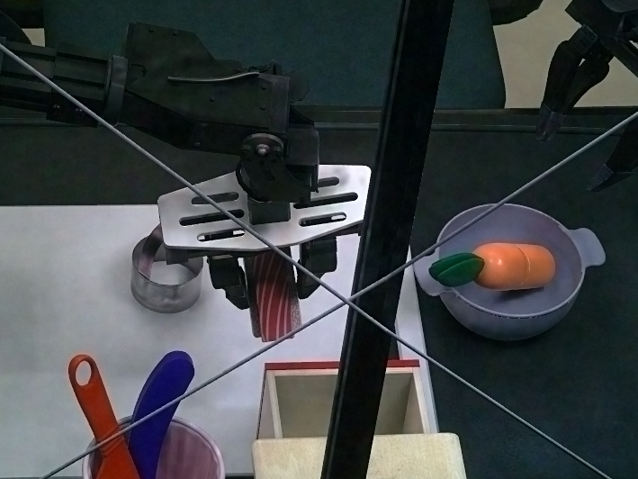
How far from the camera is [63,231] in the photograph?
7.081ft

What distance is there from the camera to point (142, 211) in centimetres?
218.2

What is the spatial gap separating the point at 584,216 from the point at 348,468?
0.853 metres

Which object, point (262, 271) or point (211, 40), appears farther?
point (211, 40)

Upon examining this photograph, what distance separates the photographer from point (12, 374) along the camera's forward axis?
205.7 centimetres

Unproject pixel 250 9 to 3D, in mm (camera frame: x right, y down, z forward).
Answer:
(-72, -242, 2843)

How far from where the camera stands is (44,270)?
83.83 inches

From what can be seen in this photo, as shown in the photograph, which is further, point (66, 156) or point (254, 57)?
point (254, 57)

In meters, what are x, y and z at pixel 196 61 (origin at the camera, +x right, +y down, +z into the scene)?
(-0.079, -0.115, 1.745)

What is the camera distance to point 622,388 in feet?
6.925

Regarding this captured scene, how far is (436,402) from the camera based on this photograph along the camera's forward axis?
2084 mm

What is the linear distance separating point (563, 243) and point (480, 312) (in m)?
0.112

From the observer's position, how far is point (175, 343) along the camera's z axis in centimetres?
209.2

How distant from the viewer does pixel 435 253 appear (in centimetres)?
211.5

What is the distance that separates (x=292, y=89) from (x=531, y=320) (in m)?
0.321

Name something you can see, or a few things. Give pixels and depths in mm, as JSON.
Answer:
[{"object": "metal cylinder", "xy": [177, 302], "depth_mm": 2104}, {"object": "orange toy carrot", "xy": [494, 263], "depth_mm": 2096}]

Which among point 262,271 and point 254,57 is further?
point 254,57

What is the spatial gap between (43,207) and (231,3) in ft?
2.364
